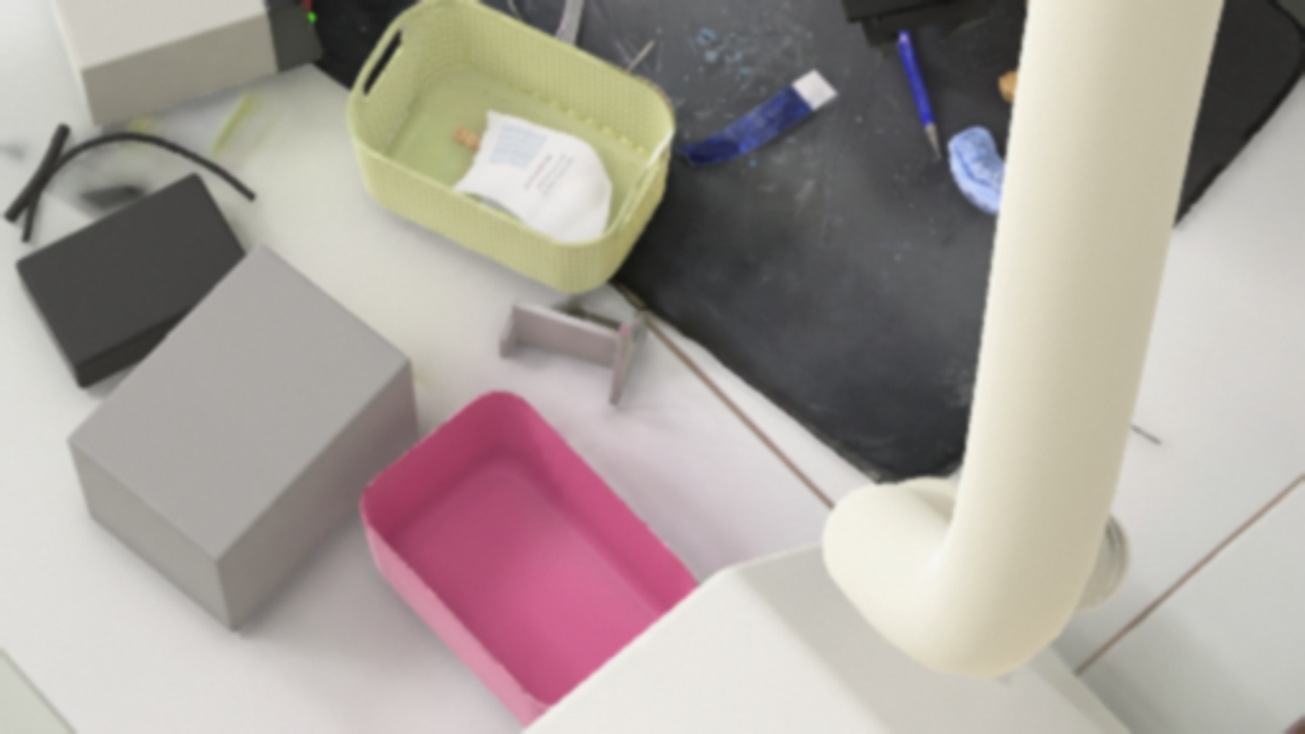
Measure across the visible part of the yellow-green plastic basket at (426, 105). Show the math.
Actual size ≈ 13.2 cm
Edges: (460, 244), (555, 38)
Size in pixels = √((555 − 460)² + (244 − 38)²) = 227 px
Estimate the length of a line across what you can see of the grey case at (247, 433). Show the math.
Actual size ≈ 18.5 cm
Edges: (135, 552), (357, 318)
Size in pixels = √((357 − 135)² + (552 − 318)²) = 323 px
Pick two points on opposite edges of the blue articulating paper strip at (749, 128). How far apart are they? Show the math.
Actual size ≈ 9.9 cm
Edges: (691, 162), (828, 83)
Size in pixels = √((828 − 691)² + (162 − 83)²) = 158 px
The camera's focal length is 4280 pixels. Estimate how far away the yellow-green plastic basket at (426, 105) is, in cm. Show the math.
Distance = focal length × actual size / size in pixels = 4280 × 13.2 / 227 = 248.9 cm
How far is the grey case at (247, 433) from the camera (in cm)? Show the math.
Distance = focal length × actual size / size in pixels = 4280 × 18.5 / 323 = 245.1 cm
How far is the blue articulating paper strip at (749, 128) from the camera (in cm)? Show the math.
Distance = focal length × actual size / size in pixels = 4280 × 9.9 / 158 = 268.2 cm
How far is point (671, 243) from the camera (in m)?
2.511
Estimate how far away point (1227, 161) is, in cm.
253.4
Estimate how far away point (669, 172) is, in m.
2.530
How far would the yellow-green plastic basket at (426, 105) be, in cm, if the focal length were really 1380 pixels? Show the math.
Distance = focal length × actual size / size in pixels = 1380 × 13.2 / 227 = 80.2 cm
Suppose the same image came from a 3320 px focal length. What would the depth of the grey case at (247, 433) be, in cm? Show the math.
Distance = focal length × actual size / size in pixels = 3320 × 18.5 / 323 = 190.2 cm
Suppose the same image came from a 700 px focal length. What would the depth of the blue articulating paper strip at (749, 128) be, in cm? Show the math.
Distance = focal length × actual size / size in pixels = 700 × 9.9 / 158 = 43.9 cm
